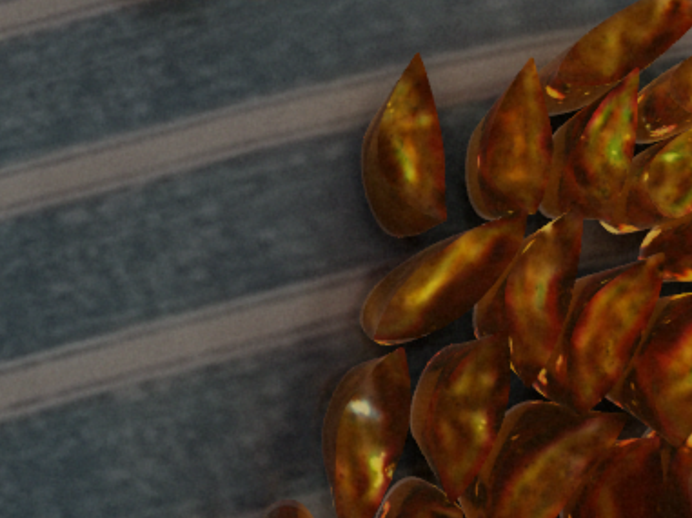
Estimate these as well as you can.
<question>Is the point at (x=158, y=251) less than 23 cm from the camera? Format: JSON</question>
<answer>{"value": true}</answer>
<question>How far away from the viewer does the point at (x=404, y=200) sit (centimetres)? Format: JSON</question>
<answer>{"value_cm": 14.5}</answer>
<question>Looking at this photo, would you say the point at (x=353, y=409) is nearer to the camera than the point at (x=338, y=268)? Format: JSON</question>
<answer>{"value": true}</answer>
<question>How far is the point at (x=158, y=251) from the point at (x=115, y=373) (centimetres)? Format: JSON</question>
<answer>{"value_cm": 4.9}</answer>
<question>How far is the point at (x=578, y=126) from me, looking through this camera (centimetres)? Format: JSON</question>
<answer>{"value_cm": 16.4}</answer>
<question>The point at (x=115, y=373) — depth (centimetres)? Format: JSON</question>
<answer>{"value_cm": 15.2}</answer>
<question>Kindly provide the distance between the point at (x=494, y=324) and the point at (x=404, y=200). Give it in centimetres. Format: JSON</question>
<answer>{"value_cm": 5.1}</answer>
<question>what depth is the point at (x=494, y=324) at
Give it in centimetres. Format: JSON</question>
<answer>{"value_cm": 14.9}</answer>
